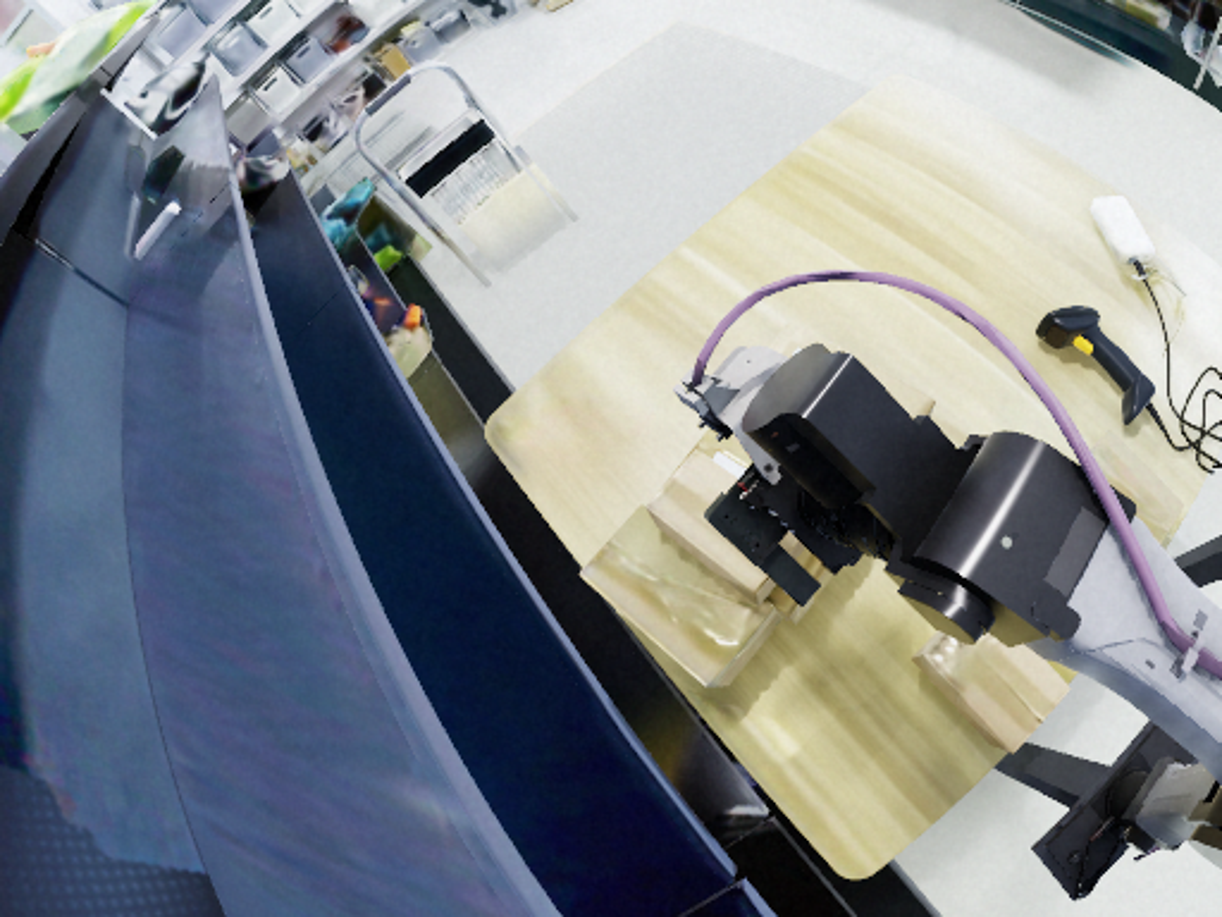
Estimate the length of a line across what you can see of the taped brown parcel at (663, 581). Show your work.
Real size ~ 19.3 cm
Endpoints: (612, 537), (751, 656)
Size in the image = sqrt((751 - 612)**2 + (656 - 537)**2) = 183 px
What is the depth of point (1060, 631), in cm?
16.8
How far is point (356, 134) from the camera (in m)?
1.478
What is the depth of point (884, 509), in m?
0.238
